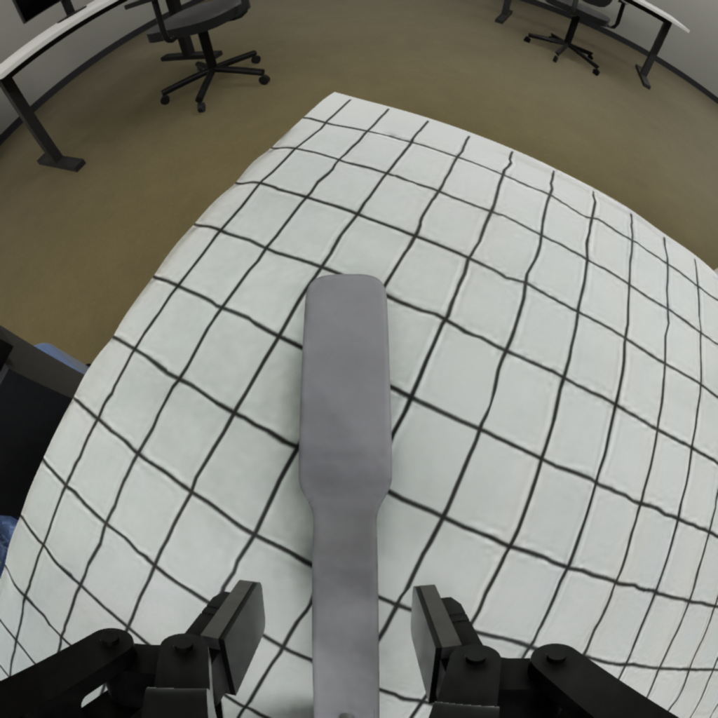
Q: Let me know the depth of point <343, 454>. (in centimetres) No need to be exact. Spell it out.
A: Fourteen centimetres.
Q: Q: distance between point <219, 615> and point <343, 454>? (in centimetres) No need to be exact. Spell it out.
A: Seven centimetres.
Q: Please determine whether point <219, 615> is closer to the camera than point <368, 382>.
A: Yes.
